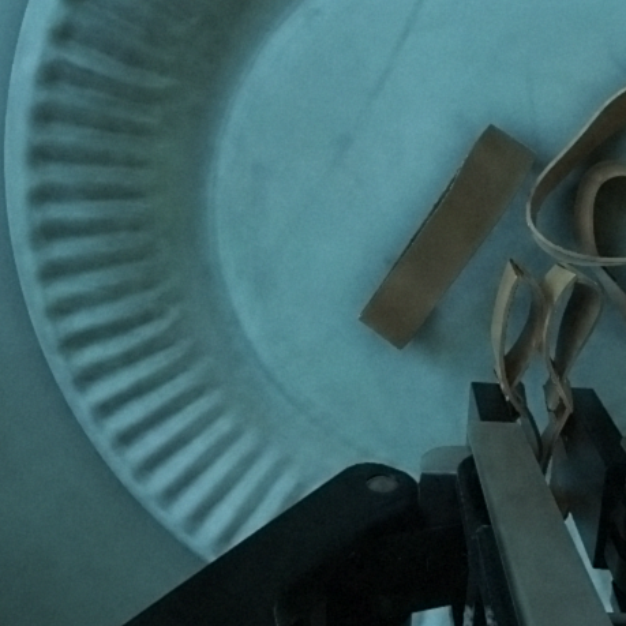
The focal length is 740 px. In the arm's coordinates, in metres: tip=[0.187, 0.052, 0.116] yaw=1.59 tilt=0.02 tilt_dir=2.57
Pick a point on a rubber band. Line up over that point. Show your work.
Rubber band: pixel (403, 304)
Where the gripper would land: (510, 385)
Gap right in the image ≈ -0.030 m
Gap up in the image ≈ 0.025 m
Image right, in the arm's axes = (cos(yaw), sin(yaw)) = (cos(1.59), sin(1.59)) = (-0.019, 1.000)
Image up, in the arm's axes = (-sin(yaw), cos(yaw)) = (-1.000, -0.019)
Move = gap right * image right + gap up * image up = -0.030 * (-0.019, 1.000) + 0.025 * (-1.000, -0.019) = (-0.024, -0.030) m
Target = tip + move = (0.187, 0.052) + (-0.024, -0.030) = (0.163, 0.022) m
Length of the move = sqrt((-0.024)^2 + (-0.030)^2) = 0.038 m
Lined up before moving (within 0.02 m)? 0.038 >= 0.02, so no
